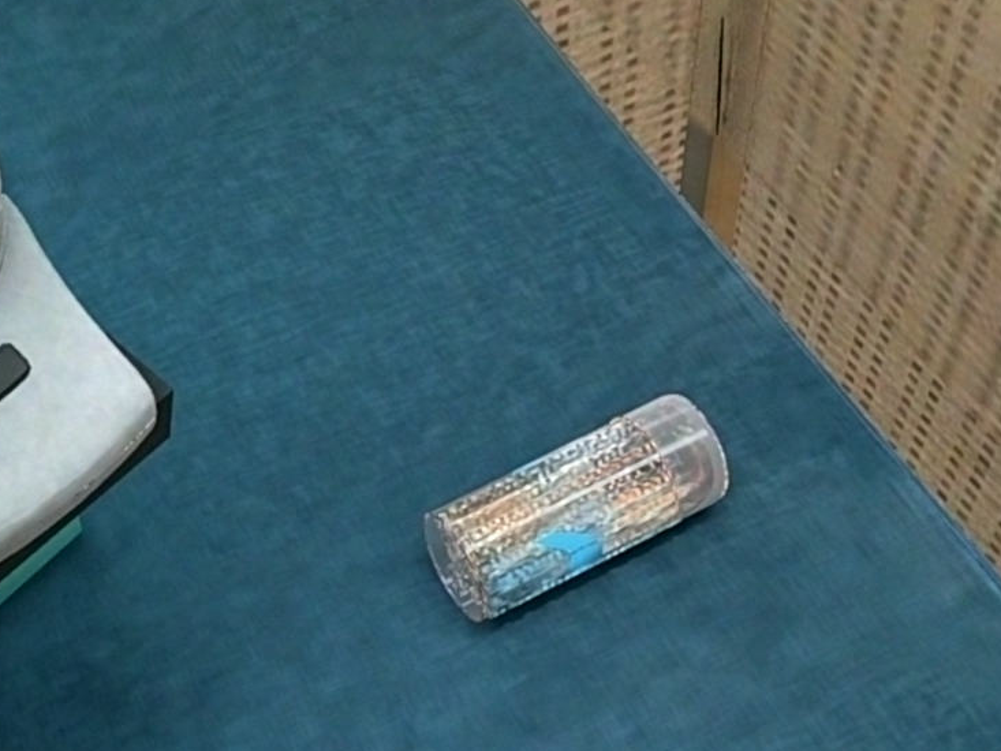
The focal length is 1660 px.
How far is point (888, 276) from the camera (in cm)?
130.2
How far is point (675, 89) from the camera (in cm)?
134.8
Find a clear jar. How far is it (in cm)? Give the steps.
Location: (591, 520)
Endpoints: (439, 575), (664, 461)
Span in the image = √((664 − 439)² + (575 − 461)²) = 252 px
Actual span ≈ 10.0 cm
Distance = focal length × actual span ÷ span in the image = 1660 × 10.0 ÷ 252 = 65.9 cm
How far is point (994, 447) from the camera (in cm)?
128.5
